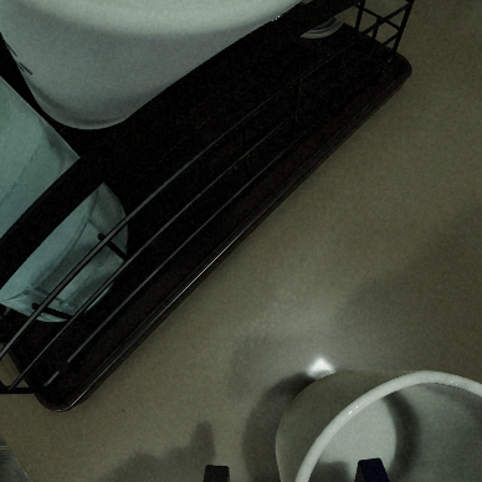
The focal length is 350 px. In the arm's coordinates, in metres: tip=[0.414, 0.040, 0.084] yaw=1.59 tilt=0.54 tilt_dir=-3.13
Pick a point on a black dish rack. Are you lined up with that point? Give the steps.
Black dish rack: at (199, 134)
Where the gripper would land: (281, 436)
Gap right in the picture: about -0.052 m
Gap up in the picture: about 0.188 m
Picture right, in the arm's axes = (cos(yaw), sin(yaw)) = (cos(1.59), sin(1.59)) = (-0.019, 1.000)
Picture up, in the arm's axes = (-sin(yaw), cos(yaw)) = (-1.000, -0.019)
Move = gap right * picture right + gap up * picture up = -0.052 * (-0.019, 1.000) + 0.188 * (-1.000, -0.019) = (-0.187, -0.056) m
Target = tip + move = (0.414, 0.040) + (-0.187, -0.056) = (0.227, -0.016) m
Distance to move = sqrt((-0.187)^2 + (-0.056)^2) = 0.195 m
Lined up (within 0.02 m)? 0.195 >= 0.02, so no
